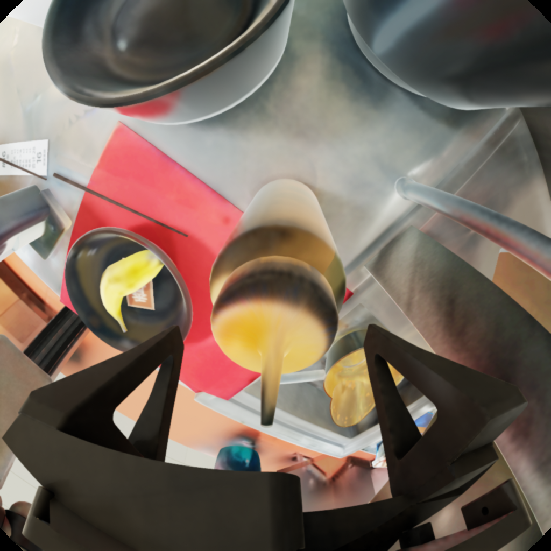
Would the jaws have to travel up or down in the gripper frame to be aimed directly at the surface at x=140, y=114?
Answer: up
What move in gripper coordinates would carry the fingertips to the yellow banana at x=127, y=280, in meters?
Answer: left by 0.191; down by 0.066; forward by 0.175
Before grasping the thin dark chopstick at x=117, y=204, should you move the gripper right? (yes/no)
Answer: no
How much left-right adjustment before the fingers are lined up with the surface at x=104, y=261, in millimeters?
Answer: left by 253
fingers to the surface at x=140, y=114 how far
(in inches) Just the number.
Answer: 7.3
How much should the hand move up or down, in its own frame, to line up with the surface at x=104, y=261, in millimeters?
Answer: down by 54
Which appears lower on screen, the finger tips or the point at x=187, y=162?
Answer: the finger tips
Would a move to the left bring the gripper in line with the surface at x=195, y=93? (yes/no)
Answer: yes
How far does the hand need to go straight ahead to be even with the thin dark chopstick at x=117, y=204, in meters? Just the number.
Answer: 0.213
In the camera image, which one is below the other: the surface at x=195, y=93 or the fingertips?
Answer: the fingertips
